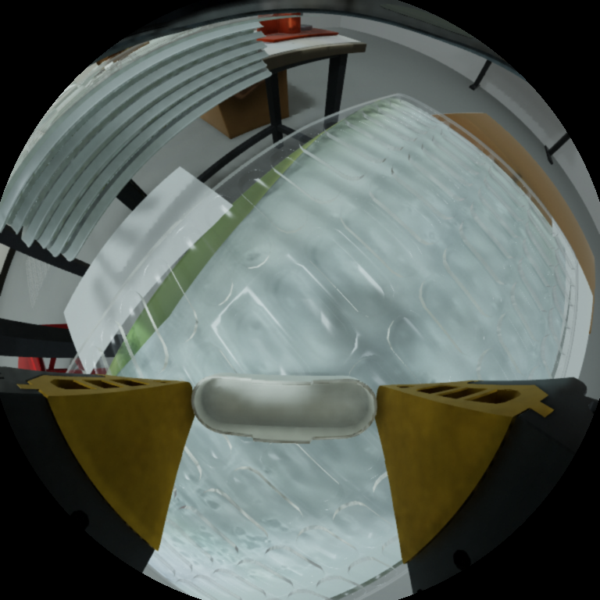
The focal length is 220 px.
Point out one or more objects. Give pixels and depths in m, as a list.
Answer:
- white shell (244,401): 0.077 m
- corrugated sheet (204,76): 0.102 m

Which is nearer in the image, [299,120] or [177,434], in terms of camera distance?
[177,434]

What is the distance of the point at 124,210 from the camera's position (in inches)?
27.71

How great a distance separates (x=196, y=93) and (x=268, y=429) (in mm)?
247

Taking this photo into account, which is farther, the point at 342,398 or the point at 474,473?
the point at 342,398

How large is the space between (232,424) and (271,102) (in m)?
0.839

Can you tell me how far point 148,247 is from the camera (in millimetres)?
168

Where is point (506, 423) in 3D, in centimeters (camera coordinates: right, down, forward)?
(2.8, 1.7, 1.6)

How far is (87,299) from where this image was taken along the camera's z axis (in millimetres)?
160

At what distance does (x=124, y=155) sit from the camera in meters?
0.103

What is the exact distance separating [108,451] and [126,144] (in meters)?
0.198

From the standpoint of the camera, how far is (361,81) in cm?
89.2

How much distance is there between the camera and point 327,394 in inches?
3.06

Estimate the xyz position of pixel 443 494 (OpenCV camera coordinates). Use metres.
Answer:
(0.028, 0.038, 0.024)

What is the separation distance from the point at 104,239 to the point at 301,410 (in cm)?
112.5

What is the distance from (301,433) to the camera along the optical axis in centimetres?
7.0

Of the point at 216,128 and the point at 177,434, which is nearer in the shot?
the point at 177,434

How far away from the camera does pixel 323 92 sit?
0.843 m
